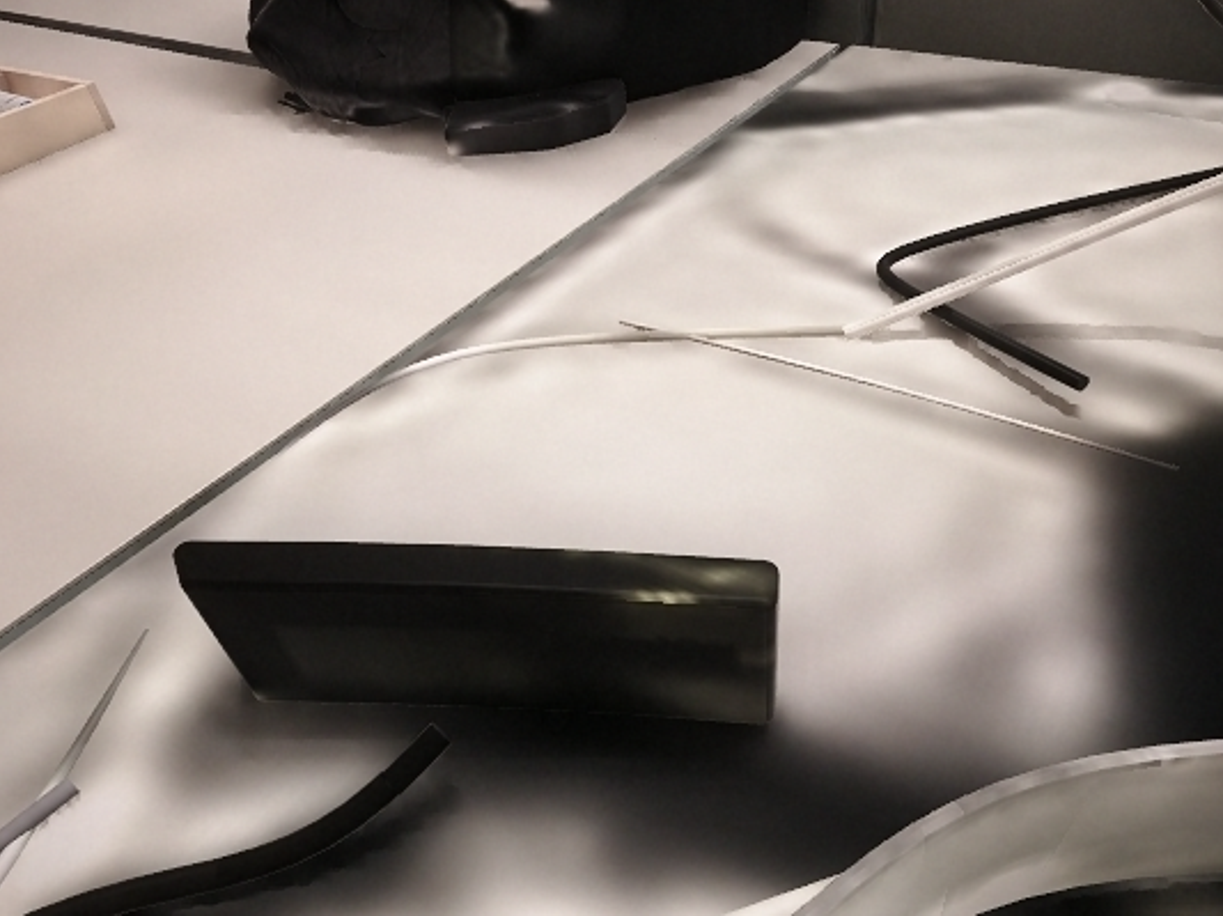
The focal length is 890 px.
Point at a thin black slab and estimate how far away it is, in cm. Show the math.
Location: (453, 611)
Edge pixels: (199, 615), (777, 641)
Apparent span = sqrt((777 - 199)**2 + (641 - 615)**2) = 579 px
True span ~ 12.0 cm
Depth = focal length * true span / apparent span = 890 * 12.0 / 579 = 18.4 cm
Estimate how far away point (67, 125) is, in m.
0.502
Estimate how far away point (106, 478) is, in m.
0.277
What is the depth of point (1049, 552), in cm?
22.6
